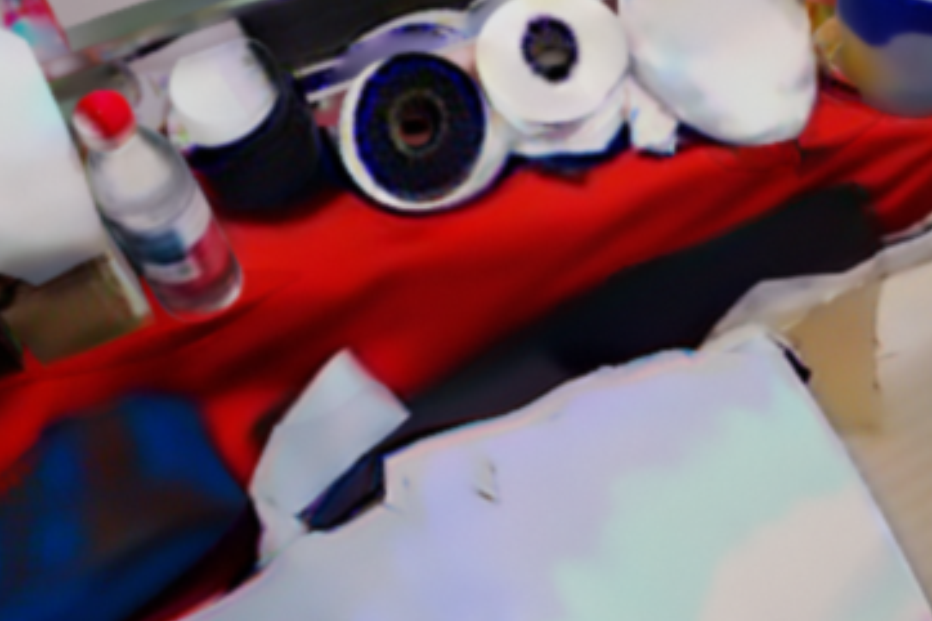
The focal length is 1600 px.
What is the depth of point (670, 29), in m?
1.093
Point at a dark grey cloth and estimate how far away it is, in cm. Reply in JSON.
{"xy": [655, 310], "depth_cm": 119.7}
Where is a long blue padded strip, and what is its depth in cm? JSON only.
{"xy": [86, 575], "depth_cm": 106.0}
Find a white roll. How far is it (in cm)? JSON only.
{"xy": [554, 76], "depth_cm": 108.8}
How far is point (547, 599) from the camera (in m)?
1.094
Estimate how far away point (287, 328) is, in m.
1.118
